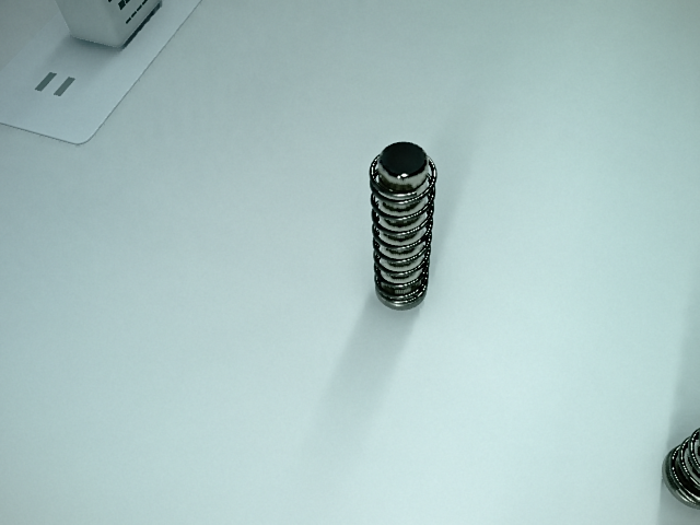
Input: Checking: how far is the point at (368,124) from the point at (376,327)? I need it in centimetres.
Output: 8.3 cm
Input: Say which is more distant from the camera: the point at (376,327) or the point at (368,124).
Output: The point at (368,124)
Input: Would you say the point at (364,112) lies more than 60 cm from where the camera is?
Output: No
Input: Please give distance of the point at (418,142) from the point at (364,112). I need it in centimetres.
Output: 2.5 cm
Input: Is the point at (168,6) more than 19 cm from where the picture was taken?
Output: Yes
